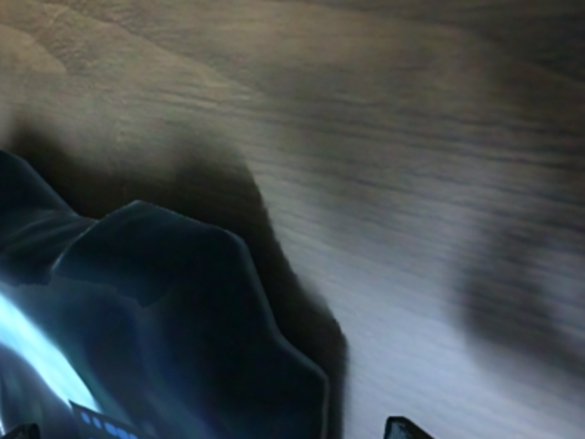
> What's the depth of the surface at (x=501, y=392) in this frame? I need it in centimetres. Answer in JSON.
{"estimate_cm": 10.9}
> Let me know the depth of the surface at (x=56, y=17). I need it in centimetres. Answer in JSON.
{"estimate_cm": 17.5}
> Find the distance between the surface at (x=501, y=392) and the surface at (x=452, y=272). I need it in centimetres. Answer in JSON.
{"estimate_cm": 2.4}
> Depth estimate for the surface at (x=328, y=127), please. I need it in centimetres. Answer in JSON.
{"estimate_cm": 12.2}
